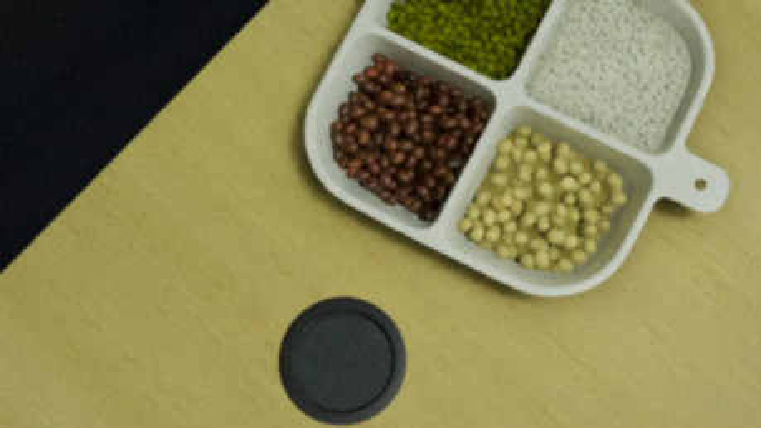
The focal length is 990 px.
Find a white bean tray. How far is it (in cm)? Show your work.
Position in the image: (662, 179)
Edges: (305, 148), (685, 148)
Apparent size = 685 − 305 = 380 px
Physical size ≈ 17.5 cm
Depth = focal length × physical size / apparent size = 990 × 17.5 / 380 = 45.6 cm
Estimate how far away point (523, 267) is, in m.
0.458
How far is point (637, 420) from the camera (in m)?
0.451
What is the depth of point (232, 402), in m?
0.458
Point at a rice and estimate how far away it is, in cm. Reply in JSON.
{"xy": [601, 20], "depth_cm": 47.6}
